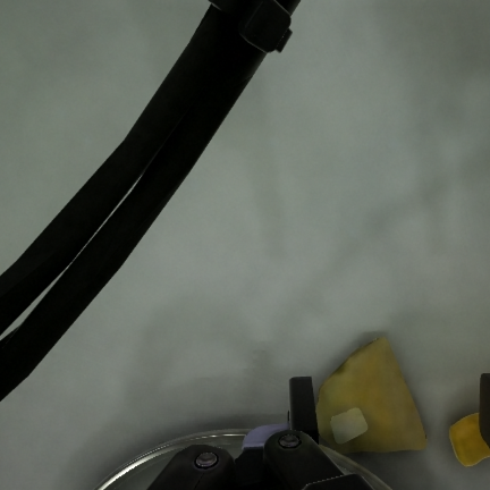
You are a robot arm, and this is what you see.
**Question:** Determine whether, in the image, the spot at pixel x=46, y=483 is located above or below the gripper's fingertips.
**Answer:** The spot at pixel x=46, y=483 appears below the gripper's fingertips in the image.

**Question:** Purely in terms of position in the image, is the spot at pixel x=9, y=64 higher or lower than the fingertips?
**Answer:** The spot at pixel x=9, y=64 is higher in the image.

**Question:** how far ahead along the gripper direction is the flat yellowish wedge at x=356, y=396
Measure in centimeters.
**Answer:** Approx. 2.7 cm.

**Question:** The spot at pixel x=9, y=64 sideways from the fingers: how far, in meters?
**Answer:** 0.138 m left.

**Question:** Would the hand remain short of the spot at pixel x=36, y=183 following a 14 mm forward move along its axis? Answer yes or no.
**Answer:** yes

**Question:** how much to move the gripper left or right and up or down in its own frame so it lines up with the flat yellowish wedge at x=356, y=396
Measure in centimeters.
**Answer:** The gripper should go 0.8 cm left and 1.3 cm down.

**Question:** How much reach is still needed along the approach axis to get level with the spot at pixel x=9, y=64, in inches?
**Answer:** 1.3 in from the fingertips.

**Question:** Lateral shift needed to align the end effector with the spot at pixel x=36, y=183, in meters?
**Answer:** 0.131 m left, roughly.

